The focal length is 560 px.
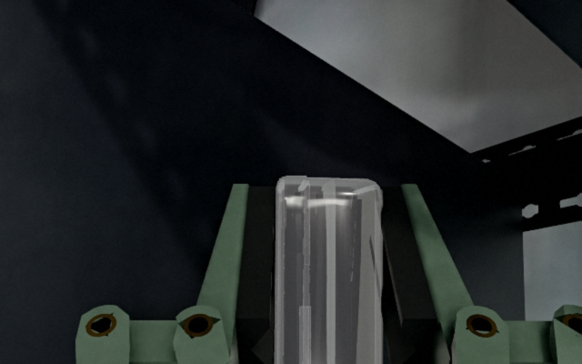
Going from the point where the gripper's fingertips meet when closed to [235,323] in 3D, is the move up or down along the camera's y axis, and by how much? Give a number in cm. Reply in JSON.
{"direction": "down", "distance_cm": 2.0}

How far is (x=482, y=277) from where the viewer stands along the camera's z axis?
13.78 inches

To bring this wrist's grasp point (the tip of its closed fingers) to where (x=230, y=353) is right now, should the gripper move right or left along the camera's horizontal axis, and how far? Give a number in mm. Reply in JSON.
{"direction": "left", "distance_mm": 22}

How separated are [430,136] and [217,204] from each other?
167 mm

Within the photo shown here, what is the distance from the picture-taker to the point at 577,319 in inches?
4.53

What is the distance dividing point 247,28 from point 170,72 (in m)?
0.054

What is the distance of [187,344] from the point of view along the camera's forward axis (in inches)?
4.31

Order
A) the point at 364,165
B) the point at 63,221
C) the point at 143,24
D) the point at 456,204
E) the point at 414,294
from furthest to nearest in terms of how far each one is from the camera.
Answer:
the point at 456,204
the point at 364,165
the point at 143,24
the point at 63,221
the point at 414,294

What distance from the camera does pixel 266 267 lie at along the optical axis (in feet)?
0.443

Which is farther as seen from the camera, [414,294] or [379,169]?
[379,169]

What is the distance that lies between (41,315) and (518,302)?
29.6cm

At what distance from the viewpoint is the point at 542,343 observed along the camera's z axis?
11.5cm

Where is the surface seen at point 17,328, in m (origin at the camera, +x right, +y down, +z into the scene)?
(-0.089, 0.048, 0.183)

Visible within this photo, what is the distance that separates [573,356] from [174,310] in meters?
0.149

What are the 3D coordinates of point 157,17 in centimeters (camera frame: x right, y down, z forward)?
(-5.8, -7.2, 24.7)

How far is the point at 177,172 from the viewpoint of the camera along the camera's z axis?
0.768ft

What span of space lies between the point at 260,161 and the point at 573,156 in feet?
0.745

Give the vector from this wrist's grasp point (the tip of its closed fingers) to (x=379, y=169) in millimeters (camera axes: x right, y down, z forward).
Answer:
(40, -17, 146)

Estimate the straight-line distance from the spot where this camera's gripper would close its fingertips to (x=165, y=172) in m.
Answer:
0.089

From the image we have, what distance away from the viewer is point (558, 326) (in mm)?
113

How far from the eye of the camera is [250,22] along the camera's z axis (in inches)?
11.06

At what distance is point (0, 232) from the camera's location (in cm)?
18.7

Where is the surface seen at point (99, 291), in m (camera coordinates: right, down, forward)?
(-0.069, 0.039, 0.202)

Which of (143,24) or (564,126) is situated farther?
(564,126)

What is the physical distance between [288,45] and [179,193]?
0.353ft

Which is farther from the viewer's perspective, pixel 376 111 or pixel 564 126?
pixel 564 126

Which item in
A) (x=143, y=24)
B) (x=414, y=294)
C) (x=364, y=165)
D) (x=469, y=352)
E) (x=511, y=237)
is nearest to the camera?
(x=469, y=352)
